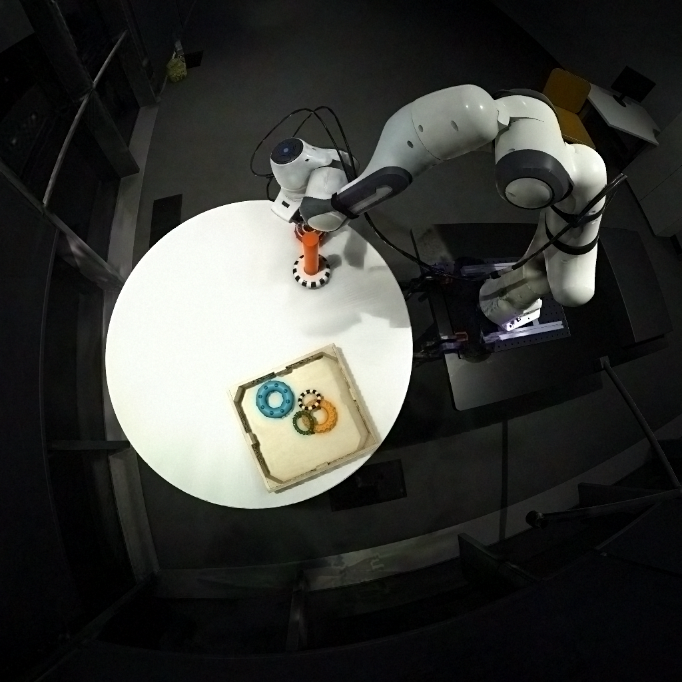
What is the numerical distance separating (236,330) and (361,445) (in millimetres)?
456

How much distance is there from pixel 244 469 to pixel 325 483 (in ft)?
0.702

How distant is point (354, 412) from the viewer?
869 mm

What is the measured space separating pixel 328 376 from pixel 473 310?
0.480m

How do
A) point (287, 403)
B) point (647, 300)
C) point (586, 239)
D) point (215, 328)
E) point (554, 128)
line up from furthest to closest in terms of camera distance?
point (647, 300) > point (215, 328) > point (287, 403) > point (586, 239) > point (554, 128)

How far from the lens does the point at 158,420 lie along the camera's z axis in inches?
32.64

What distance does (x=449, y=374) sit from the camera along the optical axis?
0.935 meters

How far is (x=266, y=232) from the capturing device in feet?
3.208

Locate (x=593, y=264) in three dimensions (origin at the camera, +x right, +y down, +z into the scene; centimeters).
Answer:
(50.1, -15.1, 53.7)

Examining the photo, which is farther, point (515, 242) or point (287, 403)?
point (515, 242)

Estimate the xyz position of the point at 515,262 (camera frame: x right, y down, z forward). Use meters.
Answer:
(0.597, -0.270, 1.040)

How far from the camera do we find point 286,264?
0.956m

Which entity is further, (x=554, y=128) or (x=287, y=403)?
(x=287, y=403)

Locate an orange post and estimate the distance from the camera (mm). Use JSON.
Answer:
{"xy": [315, 269], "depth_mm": 900}

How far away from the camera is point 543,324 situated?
963mm

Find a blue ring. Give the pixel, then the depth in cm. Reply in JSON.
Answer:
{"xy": [269, 411], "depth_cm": 82.9}

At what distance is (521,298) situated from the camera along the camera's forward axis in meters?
0.782

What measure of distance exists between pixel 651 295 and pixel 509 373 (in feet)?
2.757

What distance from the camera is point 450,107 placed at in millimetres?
368
